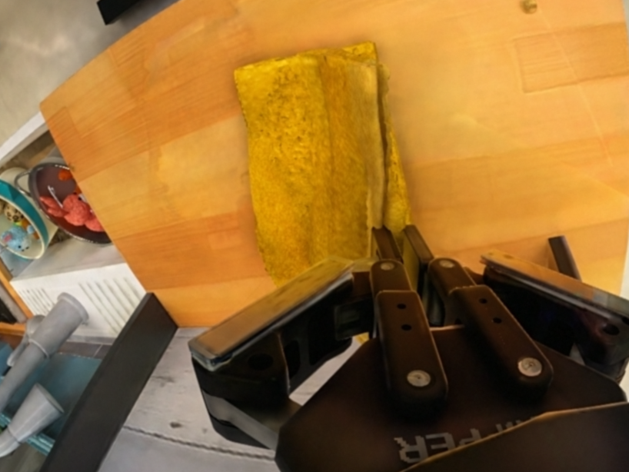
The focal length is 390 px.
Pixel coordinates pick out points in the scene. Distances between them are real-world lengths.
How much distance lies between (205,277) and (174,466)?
5.94 inches

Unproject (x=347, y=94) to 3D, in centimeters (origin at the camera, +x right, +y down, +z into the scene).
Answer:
(1.3, -5.5, 14.3)

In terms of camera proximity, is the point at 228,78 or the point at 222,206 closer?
the point at 228,78

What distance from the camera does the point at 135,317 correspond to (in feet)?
1.045

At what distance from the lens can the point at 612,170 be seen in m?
0.172

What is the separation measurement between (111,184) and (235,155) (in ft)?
0.399

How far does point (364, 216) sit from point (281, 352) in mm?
102

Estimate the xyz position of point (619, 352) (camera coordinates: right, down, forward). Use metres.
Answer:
(0.081, 0.032, 0.078)

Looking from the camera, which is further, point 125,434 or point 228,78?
point 125,434

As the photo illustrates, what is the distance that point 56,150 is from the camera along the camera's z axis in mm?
331

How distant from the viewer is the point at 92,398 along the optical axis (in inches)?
10.04

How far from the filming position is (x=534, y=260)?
22.0 cm

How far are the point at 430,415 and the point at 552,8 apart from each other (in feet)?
0.603

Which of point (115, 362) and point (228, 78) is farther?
point (115, 362)

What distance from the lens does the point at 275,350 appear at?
0.289 ft

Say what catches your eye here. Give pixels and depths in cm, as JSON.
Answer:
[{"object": "pink plushie", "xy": [78, 216], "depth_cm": 35.7}, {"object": "kitchen tap", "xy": [38, 403], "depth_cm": 26.2}, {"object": "yellow towel", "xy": [323, 187], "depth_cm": 20.8}]

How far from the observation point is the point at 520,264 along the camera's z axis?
11.3 cm

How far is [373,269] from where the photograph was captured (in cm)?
12.4
